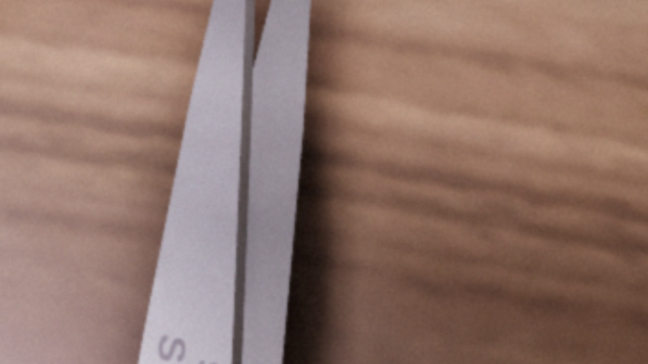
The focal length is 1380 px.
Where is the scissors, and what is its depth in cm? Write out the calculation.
Position in the image: (240, 209)
Endpoints: (170, 196), (294, 216)
Size in pixels = sqrt((294 - 170)^2 + (216 - 196)^2) = 126 px
True size: about 1.5 cm
Distance = focal length * true size / size in pixels = 1380 * 1.5 / 126 = 16.4 cm
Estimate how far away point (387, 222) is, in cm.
17.9
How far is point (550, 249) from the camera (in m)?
0.18
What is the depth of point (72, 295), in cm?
17.5
